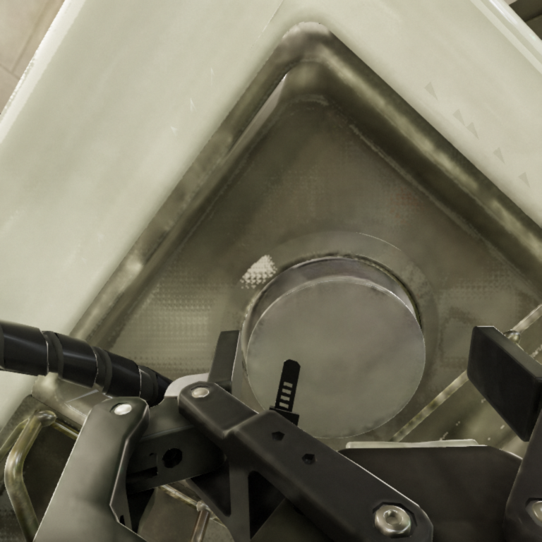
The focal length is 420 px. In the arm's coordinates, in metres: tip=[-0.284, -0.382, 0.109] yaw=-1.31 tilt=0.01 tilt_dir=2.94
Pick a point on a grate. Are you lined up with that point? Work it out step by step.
Grate: pixel (29, 431)
Spot straight below the gripper: (337, 311)
Gap right in the image: about -0.150 m
Gap up in the image: about -0.059 m
Image right, in the arm's axes = (cos(yaw), sin(yaw)) = (cos(-1.31), sin(-1.31)) = (0.258, -0.966)
Image up, in the arm's axes = (-sin(yaw), cos(yaw)) = (0.966, 0.258)
Move = gap right * image right + gap up * image up = -0.150 * (0.258, -0.966) + (-0.059) * (0.966, 0.258) = (-0.096, 0.130) m
Goal = tip + move = (-0.284, -0.382) + (-0.096, 0.130) = (-0.380, -0.252) m
Length of the move = sqrt((-0.096)^2 + 0.130^2) = 0.162 m
Lined up (within 0.02 m)? 0.162 >= 0.02, so no
